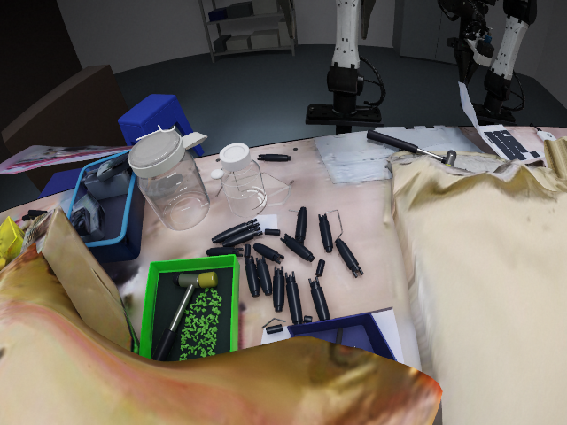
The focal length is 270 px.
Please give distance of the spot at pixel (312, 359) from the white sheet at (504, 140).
Approximately 80.7 cm
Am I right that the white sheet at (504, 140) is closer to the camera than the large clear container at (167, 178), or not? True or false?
False
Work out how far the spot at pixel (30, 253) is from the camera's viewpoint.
Approximately 23.9 cm
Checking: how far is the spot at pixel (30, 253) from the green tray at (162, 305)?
Approximately 22.7 cm
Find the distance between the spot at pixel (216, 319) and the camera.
Approximately 38.1 cm
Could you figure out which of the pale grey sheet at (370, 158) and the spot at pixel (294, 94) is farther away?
The spot at pixel (294, 94)
